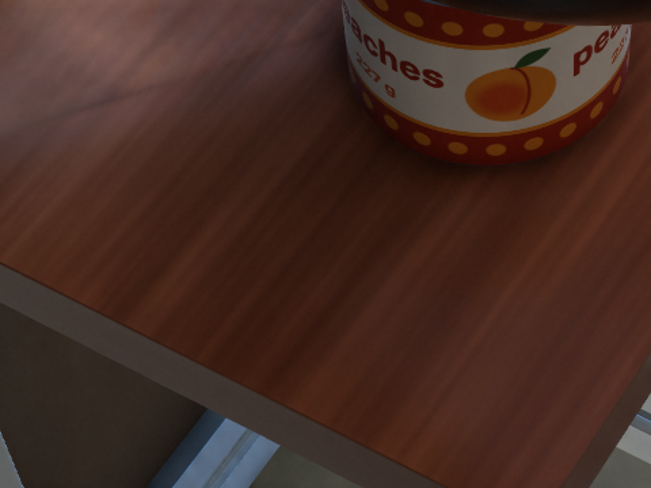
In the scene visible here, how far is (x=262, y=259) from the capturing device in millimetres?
448

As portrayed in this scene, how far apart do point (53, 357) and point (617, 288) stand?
0.684m

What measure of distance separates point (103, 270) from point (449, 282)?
0.245 ft

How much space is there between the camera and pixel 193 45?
0.485m

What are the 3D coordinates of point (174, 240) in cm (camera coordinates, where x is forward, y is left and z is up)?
(45.3, 3.3, 0.1)

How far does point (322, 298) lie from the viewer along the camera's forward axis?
0.441 meters

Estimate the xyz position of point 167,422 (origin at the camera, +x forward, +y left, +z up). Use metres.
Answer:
(1.245, 0.094, -0.107)

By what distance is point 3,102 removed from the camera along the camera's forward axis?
1.573 feet

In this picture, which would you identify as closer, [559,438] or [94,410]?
[559,438]

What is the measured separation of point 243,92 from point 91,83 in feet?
0.117

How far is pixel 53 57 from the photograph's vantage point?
486 millimetres

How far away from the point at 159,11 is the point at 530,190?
10.2 centimetres

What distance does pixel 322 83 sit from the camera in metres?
0.475

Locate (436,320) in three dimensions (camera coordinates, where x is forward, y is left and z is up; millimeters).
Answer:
(435, -23, -16)

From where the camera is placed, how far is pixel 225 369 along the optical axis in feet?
1.419

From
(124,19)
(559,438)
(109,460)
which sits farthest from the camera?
(109,460)

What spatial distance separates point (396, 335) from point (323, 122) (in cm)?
6.0

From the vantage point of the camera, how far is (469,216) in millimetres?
450

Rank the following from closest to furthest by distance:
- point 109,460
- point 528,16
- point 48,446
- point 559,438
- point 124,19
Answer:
1. point 528,16
2. point 559,438
3. point 124,19
4. point 48,446
5. point 109,460

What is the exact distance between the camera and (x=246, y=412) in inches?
17.29

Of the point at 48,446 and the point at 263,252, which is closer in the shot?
the point at 263,252

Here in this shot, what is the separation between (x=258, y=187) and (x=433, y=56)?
54mm

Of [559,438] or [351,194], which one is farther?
[351,194]
